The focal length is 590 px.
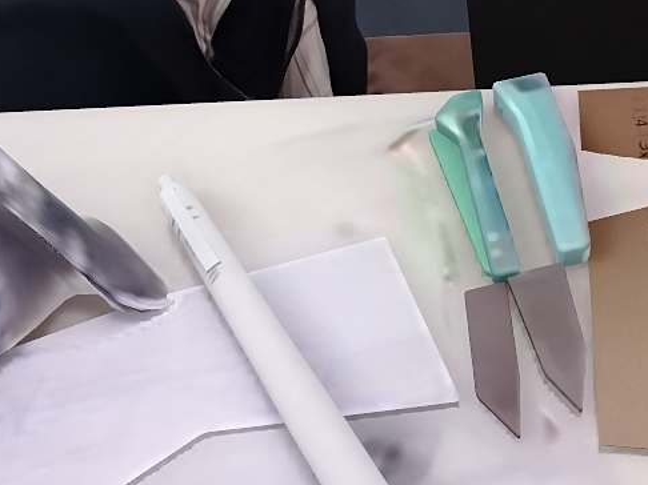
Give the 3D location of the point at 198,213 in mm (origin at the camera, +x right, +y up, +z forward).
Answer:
(-34, 8, 169)

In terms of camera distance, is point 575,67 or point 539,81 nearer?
point 539,81

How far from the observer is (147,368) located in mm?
152

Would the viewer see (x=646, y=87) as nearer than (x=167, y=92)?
Yes

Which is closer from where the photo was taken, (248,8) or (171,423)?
(171,423)

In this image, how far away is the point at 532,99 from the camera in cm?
16.7

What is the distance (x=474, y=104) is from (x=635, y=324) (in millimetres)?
82

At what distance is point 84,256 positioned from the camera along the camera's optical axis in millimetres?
153

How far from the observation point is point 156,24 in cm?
37.7

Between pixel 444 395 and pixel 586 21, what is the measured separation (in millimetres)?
185

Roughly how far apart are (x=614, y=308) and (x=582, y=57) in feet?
0.531

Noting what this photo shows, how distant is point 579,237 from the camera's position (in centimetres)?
13.3

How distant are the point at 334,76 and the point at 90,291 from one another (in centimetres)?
47.6

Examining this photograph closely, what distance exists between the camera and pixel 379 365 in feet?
0.438

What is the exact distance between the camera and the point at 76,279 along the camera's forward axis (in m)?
0.167

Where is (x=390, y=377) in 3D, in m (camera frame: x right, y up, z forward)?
(0.015, -0.030, 0.131)

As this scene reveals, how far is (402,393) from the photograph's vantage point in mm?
128

